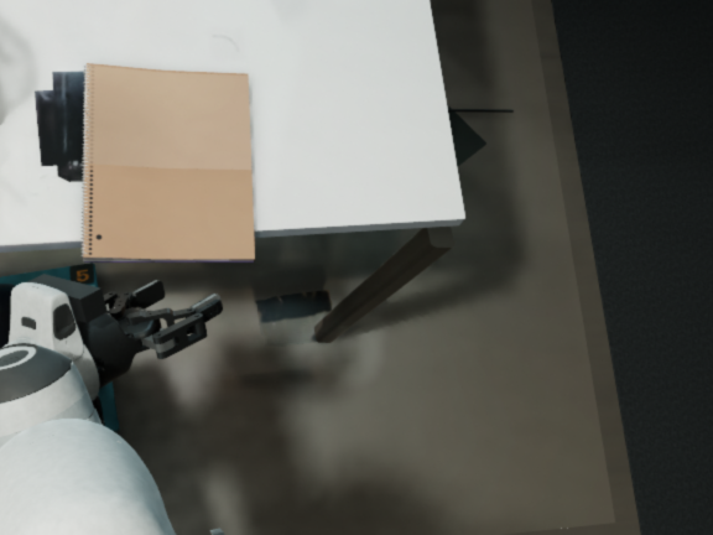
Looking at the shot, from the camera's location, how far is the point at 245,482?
6.185 ft

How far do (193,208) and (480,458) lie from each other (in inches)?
38.62

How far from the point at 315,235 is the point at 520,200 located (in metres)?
0.47

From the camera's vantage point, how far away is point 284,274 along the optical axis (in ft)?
6.64

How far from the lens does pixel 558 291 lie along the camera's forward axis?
2.12 meters

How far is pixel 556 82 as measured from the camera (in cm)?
228.4

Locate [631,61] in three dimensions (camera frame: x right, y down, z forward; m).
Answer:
(0.650, -0.487, 2.334)

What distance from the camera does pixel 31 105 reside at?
4.094 feet

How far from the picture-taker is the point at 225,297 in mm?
1986

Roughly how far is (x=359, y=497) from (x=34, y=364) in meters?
1.16

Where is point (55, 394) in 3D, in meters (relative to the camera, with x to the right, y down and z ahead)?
(-0.248, 0.105, 0.836)

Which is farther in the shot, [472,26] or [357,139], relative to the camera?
[472,26]

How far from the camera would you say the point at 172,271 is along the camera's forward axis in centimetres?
198.2

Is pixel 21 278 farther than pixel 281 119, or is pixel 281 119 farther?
pixel 21 278

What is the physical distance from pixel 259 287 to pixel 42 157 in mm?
815

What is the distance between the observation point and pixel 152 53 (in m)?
1.30

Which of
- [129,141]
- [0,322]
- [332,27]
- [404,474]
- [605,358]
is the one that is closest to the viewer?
[129,141]
